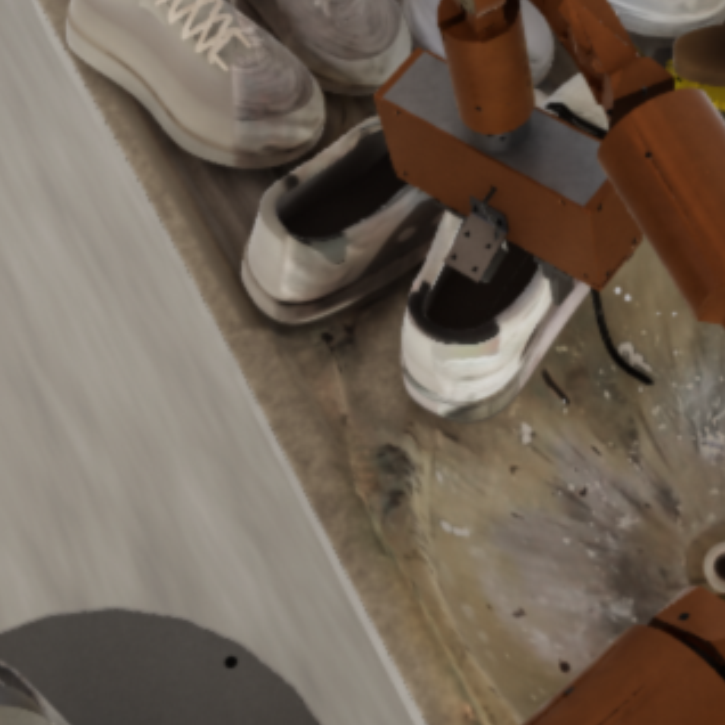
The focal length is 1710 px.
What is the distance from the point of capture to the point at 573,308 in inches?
46.68

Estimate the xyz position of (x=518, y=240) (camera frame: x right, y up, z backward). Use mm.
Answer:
(93, 73, -1018)

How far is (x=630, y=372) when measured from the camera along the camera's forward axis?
1262 millimetres

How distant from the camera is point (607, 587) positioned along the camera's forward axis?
1.251 metres

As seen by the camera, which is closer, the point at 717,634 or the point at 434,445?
the point at 717,634

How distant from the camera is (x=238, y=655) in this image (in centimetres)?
167.0

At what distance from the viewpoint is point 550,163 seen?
0.949 metres

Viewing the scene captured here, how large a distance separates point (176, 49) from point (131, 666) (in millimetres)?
680

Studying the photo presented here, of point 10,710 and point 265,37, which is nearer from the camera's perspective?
point 10,710

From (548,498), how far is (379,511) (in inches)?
6.86

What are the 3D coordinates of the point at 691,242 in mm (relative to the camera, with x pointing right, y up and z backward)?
(146, 53, -760)

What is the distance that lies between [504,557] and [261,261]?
272 mm

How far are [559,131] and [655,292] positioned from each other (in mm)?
340

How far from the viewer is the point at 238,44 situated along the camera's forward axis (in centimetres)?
127.7

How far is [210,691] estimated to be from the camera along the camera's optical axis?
1.656 metres

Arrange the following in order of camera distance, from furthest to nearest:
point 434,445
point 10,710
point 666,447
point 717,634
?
1. point 666,447
2. point 434,445
3. point 10,710
4. point 717,634

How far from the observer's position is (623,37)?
2.664ft

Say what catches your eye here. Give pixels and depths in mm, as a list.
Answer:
- beige running shoe [240,71]: 1269 mm
